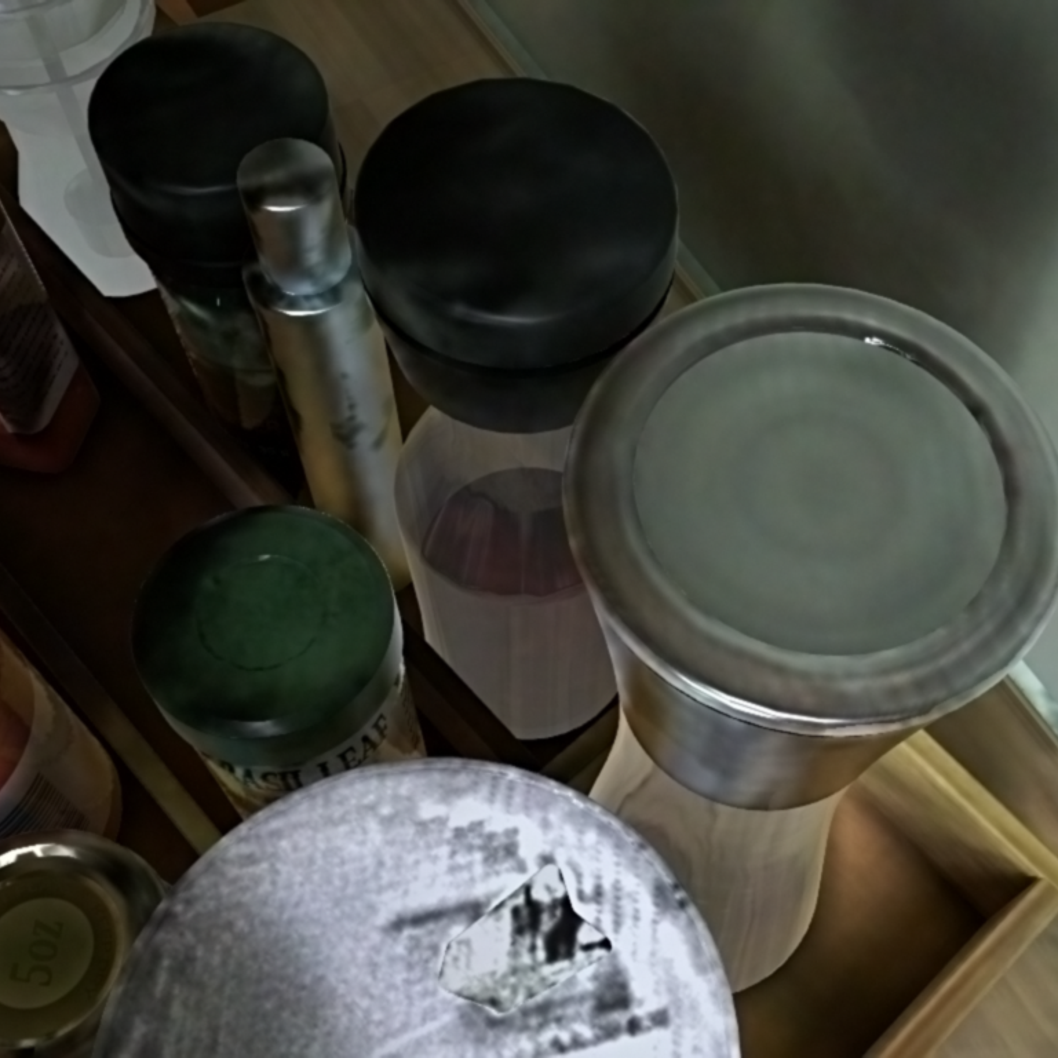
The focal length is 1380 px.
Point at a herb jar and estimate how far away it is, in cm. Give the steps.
Location: (273, 675)
Edge pixels: (151, 696), (398, 610)
Apparent size = sqrt((398 - 151)^2 + (696 - 610)^2) = 262 px
Real size ≈ 4.5 cm
Distance = focal length * real size / apparent size = 1380 * 4.5 / 262 = 23.7 cm
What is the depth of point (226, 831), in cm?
33.5
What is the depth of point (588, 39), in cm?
43.9
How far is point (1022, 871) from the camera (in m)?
0.306
